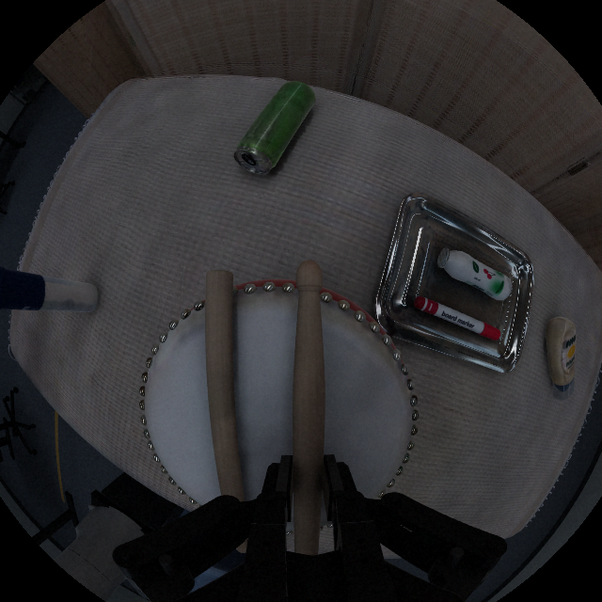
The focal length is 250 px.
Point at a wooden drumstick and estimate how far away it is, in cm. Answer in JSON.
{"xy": [309, 372], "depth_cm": 11.3}
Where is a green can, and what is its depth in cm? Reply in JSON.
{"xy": [269, 143], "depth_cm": 24.4}
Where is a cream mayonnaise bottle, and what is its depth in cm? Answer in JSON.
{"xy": [562, 344], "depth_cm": 23.2}
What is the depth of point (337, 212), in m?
0.289
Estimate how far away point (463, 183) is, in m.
0.289
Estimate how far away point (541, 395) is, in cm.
27.0
